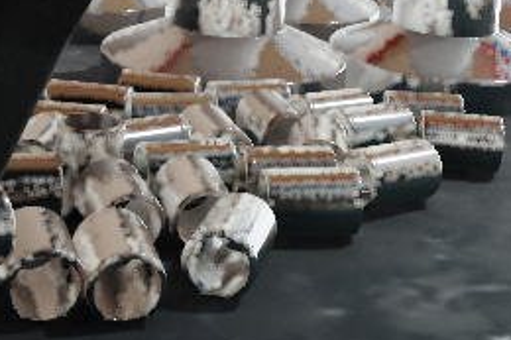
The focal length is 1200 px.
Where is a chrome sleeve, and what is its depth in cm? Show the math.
Location: (462, 148)
Opposite edges: (458, 168), (462, 114)
Span in the image = √((462 - 458)² + (168 - 114)²) = 54 px
True span ≈ 1.1 cm
Depth = focal length × true span / span in the image = 1200 × 1.1 / 54 = 24.4 cm
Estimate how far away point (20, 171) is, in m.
0.188
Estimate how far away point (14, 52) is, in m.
0.140
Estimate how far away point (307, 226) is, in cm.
19.4
